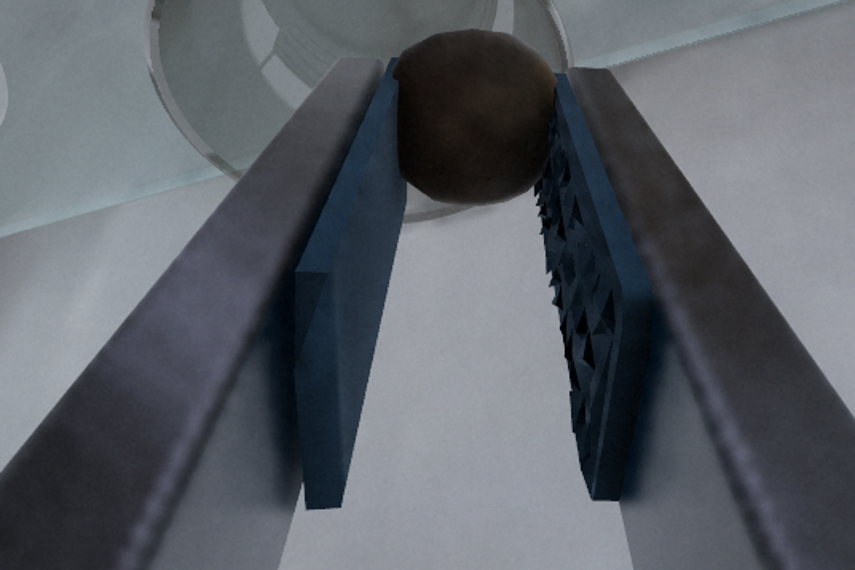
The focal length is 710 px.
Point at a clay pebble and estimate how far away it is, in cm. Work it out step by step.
Pixel: (447, 154)
Endpoints: (475, 29), (475, 205)
Size in pixels = 205 - 29 = 176 px
Actual size ≈ 2.1 cm
Depth = focal length * actual size / size in pixels = 710 * 2.1 / 176 = 8.5 cm
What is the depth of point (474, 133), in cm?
8.0
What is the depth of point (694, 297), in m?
0.043
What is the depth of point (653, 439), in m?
0.044
